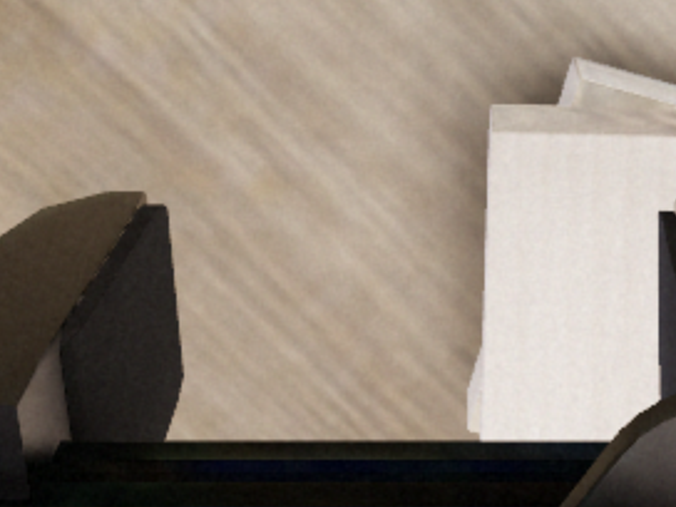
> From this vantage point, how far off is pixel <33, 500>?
The camera is 10.2 centimetres from pixel <33, 500>.
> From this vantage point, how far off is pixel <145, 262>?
The camera is 13.2 centimetres from pixel <145, 262>.
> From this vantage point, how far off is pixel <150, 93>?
The camera is 21.4 centimetres from pixel <150, 93>.
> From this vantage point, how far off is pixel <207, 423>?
The camera is 23.5 centimetres from pixel <207, 423>.
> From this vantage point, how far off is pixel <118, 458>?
The camera is 10.7 centimetres from pixel <118, 458>.
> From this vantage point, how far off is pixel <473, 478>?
The camera is 10.5 centimetres from pixel <473, 478>.
